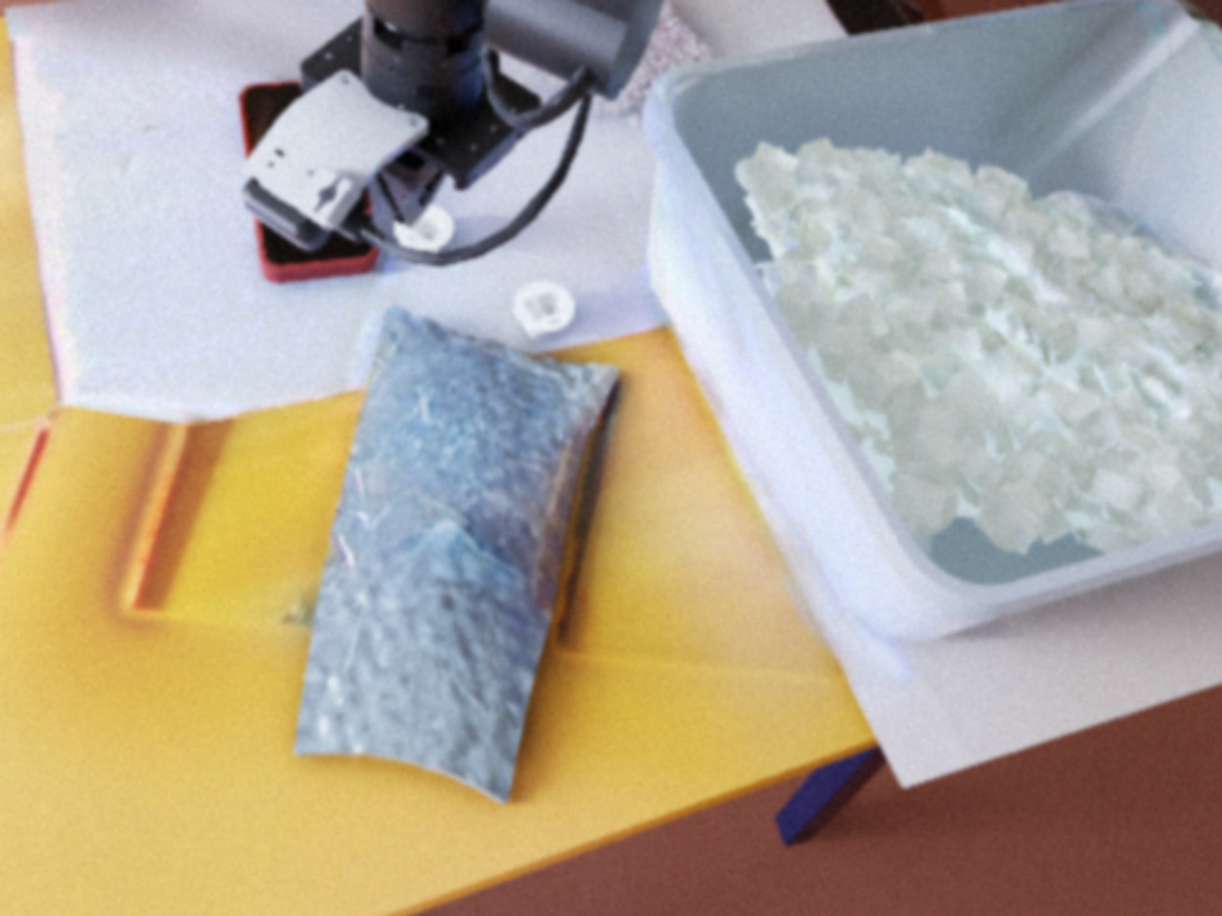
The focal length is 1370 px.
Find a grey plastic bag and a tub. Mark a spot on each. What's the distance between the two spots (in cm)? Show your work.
Grey plastic bag: pixel (460, 543), depth ≈ 62.9 cm
Tub: pixel (1147, 370), depth ≈ 67.1 cm
Difference across the image ≈ 34.3 cm
Depth difference = 67.1 - 62.9 = 4.2 cm
Total distance = √(difference across the image² + depth difference²) = √(34.3² + 4.2²) = 34.6 cm
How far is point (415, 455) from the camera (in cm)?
65.4
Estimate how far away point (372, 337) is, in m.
0.720
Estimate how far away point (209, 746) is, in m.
0.585
